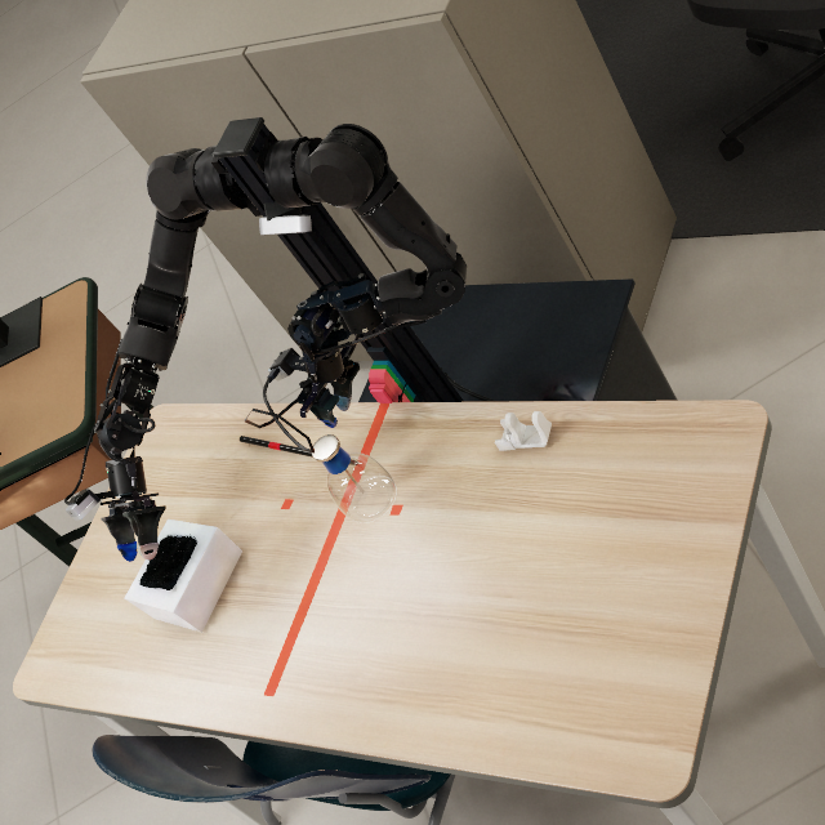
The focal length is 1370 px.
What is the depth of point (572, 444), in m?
2.052
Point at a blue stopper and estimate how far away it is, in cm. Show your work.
Position in the image: (335, 453)
Opposite edges: (317, 439), (346, 469)
Apparent size = √((346 − 317)² + (469 − 439)²) = 42 px
Actual size ≈ 6.3 cm
Distance from the camera = focal length × actual size / apparent size = 1370 × 6.3 / 42 = 205.5 cm
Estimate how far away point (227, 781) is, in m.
2.121
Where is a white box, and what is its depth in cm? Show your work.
Position in the image: (194, 597)
Opposite edges: (160, 619), (207, 526)
Apparent size = √((207 − 160)² + (619 − 526)²) = 104 px
Actual size ≈ 16.8 cm
Distance from the camera = focal length × actual size / apparent size = 1370 × 16.8 / 104 = 221.3 cm
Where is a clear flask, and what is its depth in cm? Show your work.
Position in the image: (365, 495)
Opposite edges: (341, 510), (384, 467)
Apparent size = √((384 − 341)² + (510 − 467)²) = 61 px
Actual size ≈ 9.4 cm
Distance from the camera = focal length × actual size / apparent size = 1370 × 9.4 / 61 = 211.1 cm
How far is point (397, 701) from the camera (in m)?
1.920
